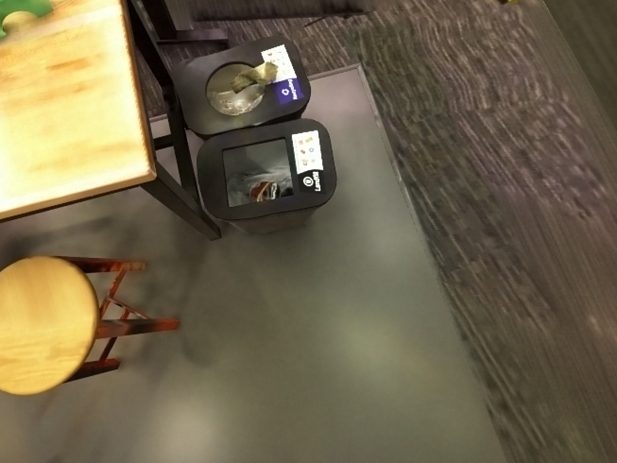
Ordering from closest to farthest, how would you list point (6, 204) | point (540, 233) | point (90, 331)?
point (6, 204)
point (90, 331)
point (540, 233)

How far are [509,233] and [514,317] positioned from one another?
0.315m

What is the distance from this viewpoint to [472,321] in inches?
64.45

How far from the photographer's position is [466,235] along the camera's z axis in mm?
1687

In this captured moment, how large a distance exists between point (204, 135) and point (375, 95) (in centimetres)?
90.5

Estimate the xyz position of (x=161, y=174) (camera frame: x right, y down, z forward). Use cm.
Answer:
(-31.8, -12.4, 80.2)

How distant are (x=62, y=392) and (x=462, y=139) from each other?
1911 mm

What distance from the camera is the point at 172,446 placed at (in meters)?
1.491

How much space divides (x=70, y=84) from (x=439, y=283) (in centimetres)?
143.3

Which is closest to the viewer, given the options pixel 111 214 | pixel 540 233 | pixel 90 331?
pixel 90 331

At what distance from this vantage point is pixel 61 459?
4.767 feet

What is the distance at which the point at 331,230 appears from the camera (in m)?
1.653

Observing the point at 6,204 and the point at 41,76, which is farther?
the point at 41,76

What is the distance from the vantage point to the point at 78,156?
2.225 ft

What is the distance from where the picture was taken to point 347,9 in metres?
1.822

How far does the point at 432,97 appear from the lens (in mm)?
1773

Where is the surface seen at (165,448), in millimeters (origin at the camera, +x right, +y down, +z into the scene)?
(-535, 789, 1488)

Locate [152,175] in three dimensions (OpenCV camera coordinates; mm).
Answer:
(-295, -107, 701)

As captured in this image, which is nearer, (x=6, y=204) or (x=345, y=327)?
(x=6, y=204)

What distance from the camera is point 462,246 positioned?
66.11 inches

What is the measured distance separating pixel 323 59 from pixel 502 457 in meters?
1.671

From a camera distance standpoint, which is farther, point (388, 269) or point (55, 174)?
point (388, 269)

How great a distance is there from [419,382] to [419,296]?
303mm
